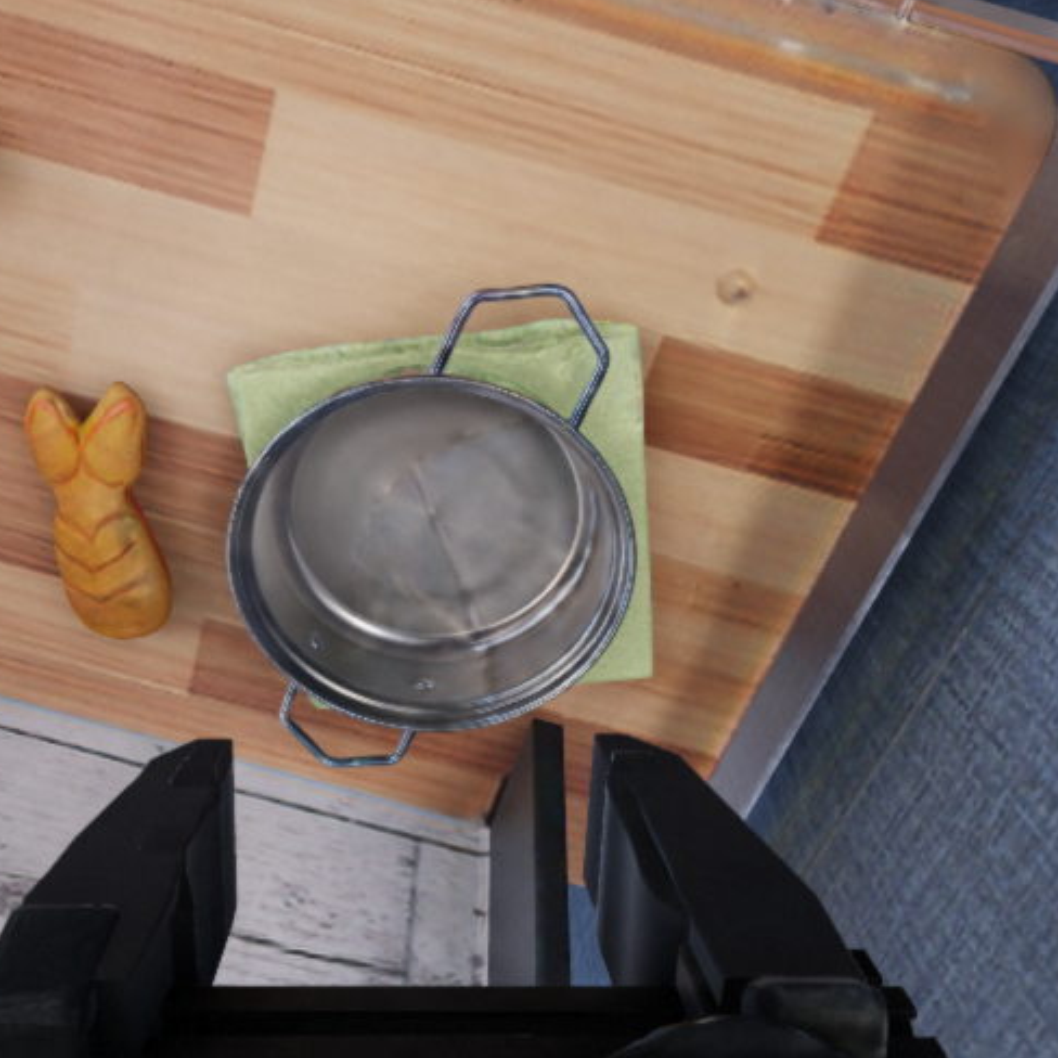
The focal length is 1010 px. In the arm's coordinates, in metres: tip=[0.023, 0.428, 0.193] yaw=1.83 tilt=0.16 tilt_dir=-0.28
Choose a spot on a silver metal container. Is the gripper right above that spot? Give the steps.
Silver metal container: pixel (460, 603)
Where the gripper would land: (443, 439)
Error right in the image ≈ 0.007 m
Error up in the image ≈ -0.051 m
Image right, in the arm's axes = (cos(yaw), sin(yaw)) = (cos(1.83), sin(1.83)) = (-0.256, 0.967)
Image up, in the arm's axes = (-sin(yaw), cos(yaw)) = (-0.967, -0.256)
Move = error right × image right + error up × image up = 0.007 × (-0.256, 0.967) + (-0.051) × (-0.967, -0.256) = (0.048, 0.020) m
New position = tip + move = (0.023, 0.428) + (0.048, 0.020) = (0.071, 0.448) m
Length of the move = √(0.048² + 0.020²) = 0.052 m
Lined up (within 0.02 m)? 0.052 ≥ 0.02, so no
